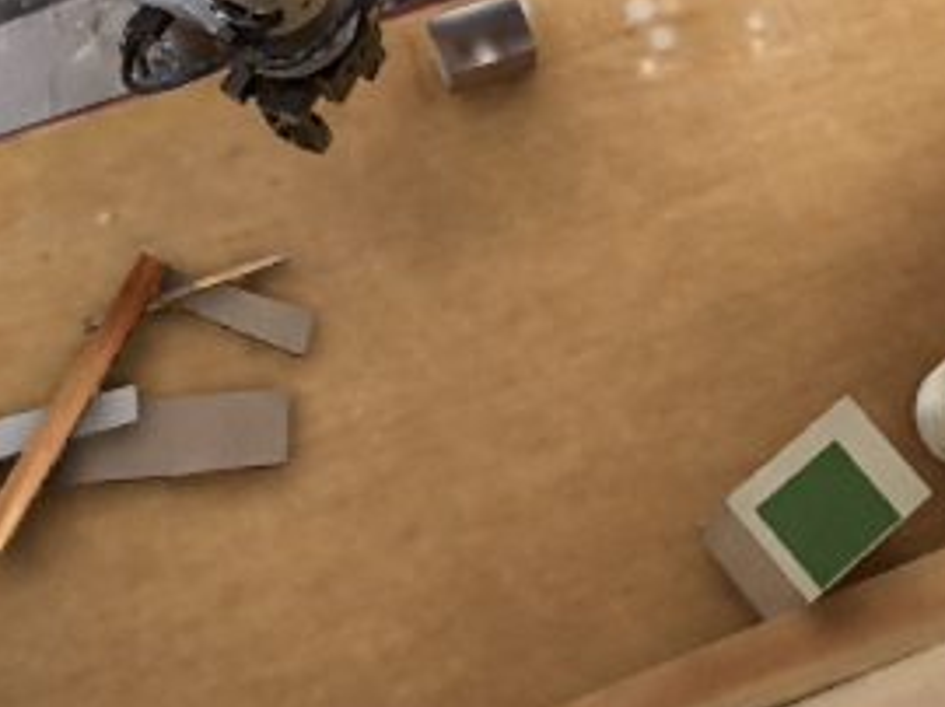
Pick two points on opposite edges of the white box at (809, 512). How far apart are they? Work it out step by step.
Physical size ≈ 6.1 cm
Edges: (767, 463), (853, 564)
Size in pixels = sqrt((853 - 767)^2 + (564 - 463)^2) = 133 px
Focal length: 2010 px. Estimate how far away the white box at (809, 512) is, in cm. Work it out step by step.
Distance = focal length * physical size / size in pixels = 2010 * 6.1 / 133 = 92.2 cm
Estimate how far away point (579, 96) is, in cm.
112.5
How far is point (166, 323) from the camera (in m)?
1.055
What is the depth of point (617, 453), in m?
1.055
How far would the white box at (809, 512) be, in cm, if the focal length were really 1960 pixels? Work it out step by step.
Distance = focal length * physical size / size in pixels = 1960 * 6.1 / 133 = 89.9 cm
